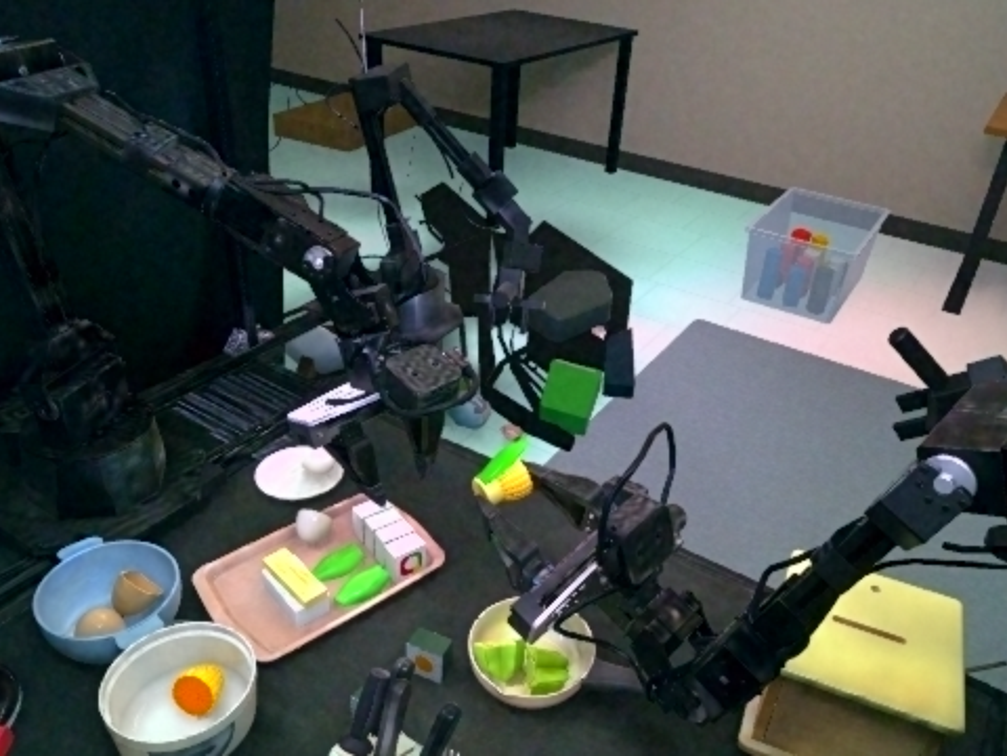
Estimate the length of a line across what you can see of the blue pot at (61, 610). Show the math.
Actual size ≈ 12.3 cm
Opposite edges: (34, 600), (180, 600)
Size in the image = 180 - 34 = 146 px
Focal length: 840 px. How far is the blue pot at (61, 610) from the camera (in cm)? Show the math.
Distance = focal length * actual size / size in the image = 840 * 12.3 / 146 = 70.8 cm
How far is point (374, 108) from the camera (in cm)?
108.9
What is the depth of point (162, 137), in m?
0.678
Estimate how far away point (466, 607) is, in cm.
84.0
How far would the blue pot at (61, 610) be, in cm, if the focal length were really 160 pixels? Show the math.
Distance = focal length * actual size / size in the image = 160 * 12.3 / 146 = 13.5 cm
